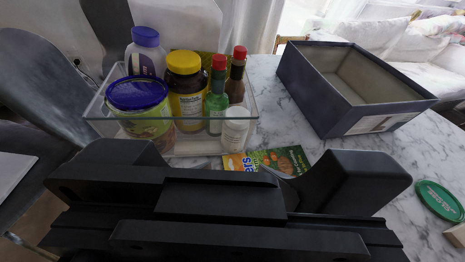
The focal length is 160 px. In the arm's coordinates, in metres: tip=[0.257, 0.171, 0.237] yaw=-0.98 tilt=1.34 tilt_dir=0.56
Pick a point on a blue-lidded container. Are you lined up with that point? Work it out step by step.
Blue-lidded container: at (132, 94)
Spot straight below the gripper: (223, 204)
Error right in the picture ≈ -0.158 m
Error up in the picture ≈ 0.113 m
Picture right, in the arm's axes = (cos(yaw), sin(yaw)) = (cos(-0.98), sin(-0.98)) = (0.557, -0.830)
Picture up, in the arm's axes = (-sin(yaw), cos(yaw)) = (0.830, 0.557)
Move = error right · picture right + error up · picture up = -0.158 · (0.557, -0.830) + 0.113 · (0.830, 0.557) = (0.006, 0.194) m
Goal = tip + move = (0.257, 0.171) + (0.006, 0.194) = (0.263, 0.365) m
Length of the move = √(0.006² + 0.194²) = 0.194 m
Lined up (within 0.02 m)? 0.194 ≥ 0.02, so no
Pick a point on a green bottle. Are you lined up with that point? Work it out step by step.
Green bottle: at (215, 99)
Spot straight below the gripper: (223, 204)
Error right in the picture ≈ -0.035 m
Error up in the picture ≈ 0.147 m
Picture right, in the arm's axes = (cos(yaw), sin(yaw)) = (cos(-0.98), sin(-0.98)) = (0.557, -0.830)
Picture up, in the arm's axes = (-sin(yaw), cos(yaw)) = (0.830, 0.557)
Move = error right · picture right + error up · picture up = -0.035 · (0.557, -0.830) + 0.147 · (0.830, 0.557) = (0.103, 0.111) m
Goal = tip + move = (0.257, 0.171) + (0.103, 0.111) = (0.360, 0.282) m
Length of the move = √(0.103² + 0.111²) = 0.151 m
Lined up (within 0.02 m)? 0.151 ≥ 0.02, so no
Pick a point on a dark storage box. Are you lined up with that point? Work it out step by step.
Dark storage box: at (321, 84)
Spot straight below the gripper: (223, 204)
Error right in the picture ≈ 0.211 m
Error up in the picture ≈ 0.264 m
Picture right, in the arm's axes = (cos(yaw), sin(yaw)) = (cos(-0.98), sin(-0.98)) = (0.557, -0.830)
Picture up, in the arm's axes = (-sin(yaw), cos(yaw)) = (0.830, 0.557)
Move = error right · picture right + error up · picture up = 0.211 · (0.557, -0.830) + 0.264 · (0.830, 0.557) = (0.337, -0.028) m
Goal = tip + move = (0.257, 0.171) + (0.337, -0.028) = (0.594, 0.143) m
Length of the move = √(0.337² + (-0.028)²) = 0.338 m
Lined up (within 0.02 m)? 0.338 ≥ 0.02, so no
